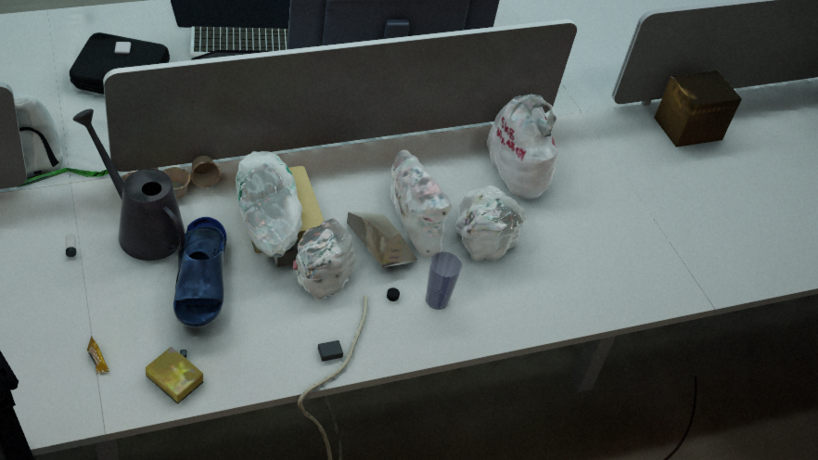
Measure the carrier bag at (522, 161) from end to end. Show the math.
Actual size ≈ 26.0 cm
Opposite edges: (519, 95), (525, 198)
Size in pixels = √((525 - 519)² + (198 - 95)²) = 103 px
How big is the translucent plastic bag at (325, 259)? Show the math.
Actual size ≈ 15.9 cm
Opposite edges: (319, 225), (331, 294)
Size in pixels = √((331 - 319)² + (294 - 225)²) = 70 px
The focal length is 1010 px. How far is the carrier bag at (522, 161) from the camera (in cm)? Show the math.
Distance = focal length × actual size / size in pixels = 1010 × 26.0 / 103 = 255.0 cm
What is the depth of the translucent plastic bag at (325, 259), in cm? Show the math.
Distance = focal length × actual size / size in pixels = 1010 × 15.9 / 70 = 229.4 cm
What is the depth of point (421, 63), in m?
2.514
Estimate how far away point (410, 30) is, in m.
2.676
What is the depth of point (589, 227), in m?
2.514
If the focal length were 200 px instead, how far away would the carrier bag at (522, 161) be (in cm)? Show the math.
Distance = focal length × actual size / size in pixels = 200 × 26.0 / 103 = 50.5 cm
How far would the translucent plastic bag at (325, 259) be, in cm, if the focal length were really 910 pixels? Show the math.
Distance = focal length × actual size / size in pixels = 910 × 15.9 / 70 = 206.7 cm
